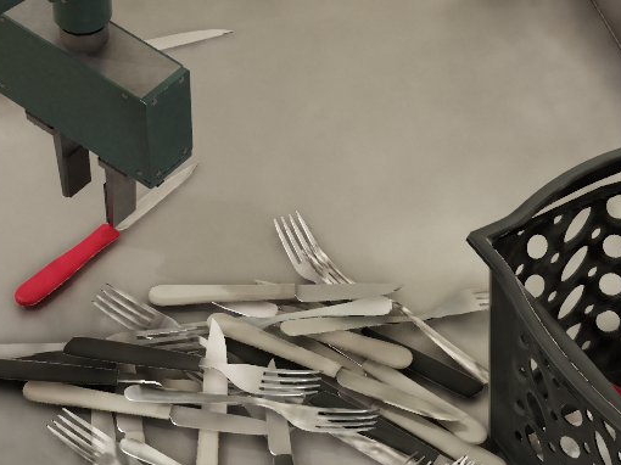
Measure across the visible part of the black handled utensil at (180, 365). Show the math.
Real size ≈ 18.2 cm
Endpoints: (63, 349), (320, 386)
Apparent size = √((320 - 63)² + (386 - 349)²) = 260 px
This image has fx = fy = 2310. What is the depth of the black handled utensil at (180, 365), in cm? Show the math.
Distance = focal length · real size / apparent size = 2310 · 18.2 / 260 = 161.7 cm
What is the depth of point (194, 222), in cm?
172.8
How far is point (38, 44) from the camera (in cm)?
155.1
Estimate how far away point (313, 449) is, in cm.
158.9
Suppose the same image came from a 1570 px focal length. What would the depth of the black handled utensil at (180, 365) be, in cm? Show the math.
Distance = focal length · real size / apparent size = 1570 · 18.2 / 260 = 109.9 cm
